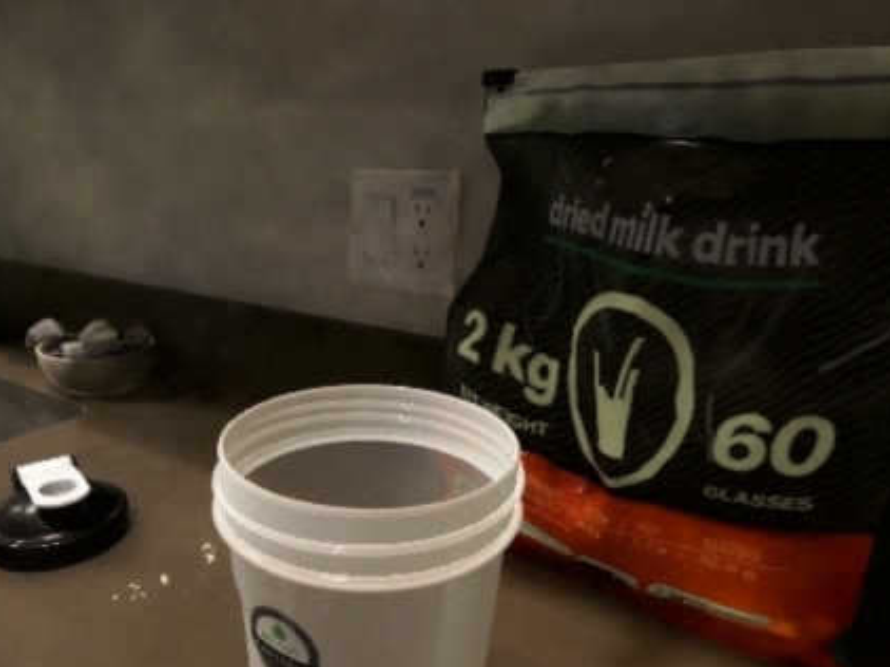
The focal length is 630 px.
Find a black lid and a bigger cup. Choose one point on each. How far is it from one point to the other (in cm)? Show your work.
Black lid: pixel (60, 505), depth: about 41.2 cm
Bigger cup: pixel (372, 651), depth: about 16.3 cm
Offset across the image: about 21.4 cm
Depth offset = 41.2 - 16.3 = 24.9 cm
Distance = sqrt(offset across the image^2 + depth offset^2) = sqrt(21.4^2 + 24.9^2) = 32.8 cm
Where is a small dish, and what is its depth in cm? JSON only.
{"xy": [129, 366], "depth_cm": 70.9}
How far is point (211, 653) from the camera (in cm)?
35.4
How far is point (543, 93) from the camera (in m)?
0.406
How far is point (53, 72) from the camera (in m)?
0.798
